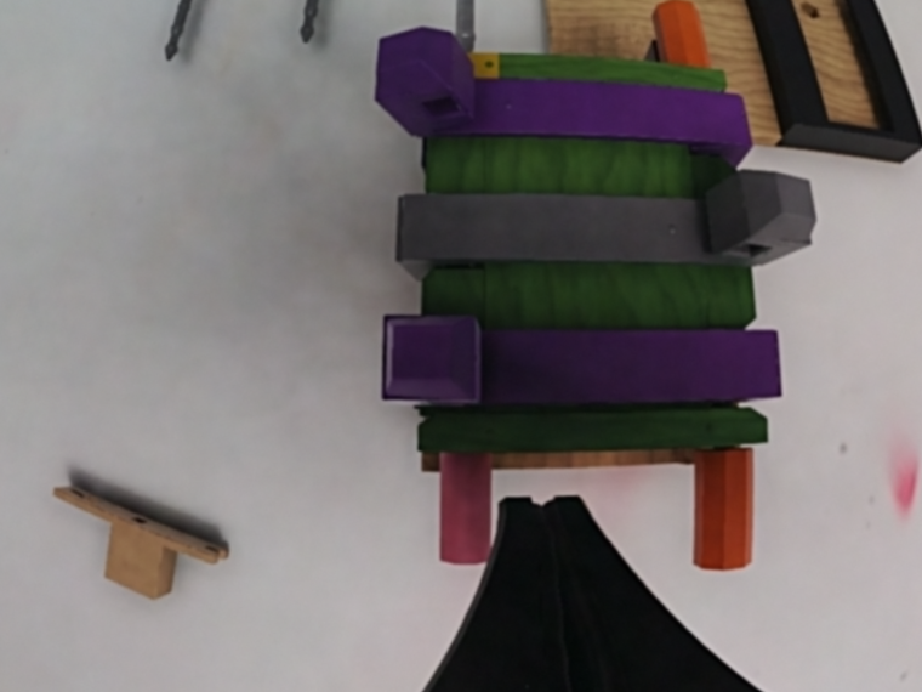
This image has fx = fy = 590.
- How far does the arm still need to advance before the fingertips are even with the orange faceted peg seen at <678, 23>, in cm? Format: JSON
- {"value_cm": 6.9}
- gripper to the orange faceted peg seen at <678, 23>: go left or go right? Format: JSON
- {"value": "right"}
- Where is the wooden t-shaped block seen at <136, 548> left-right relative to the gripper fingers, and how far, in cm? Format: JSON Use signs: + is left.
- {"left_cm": 11.3}
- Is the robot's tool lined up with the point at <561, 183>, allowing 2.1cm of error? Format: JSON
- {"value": false}
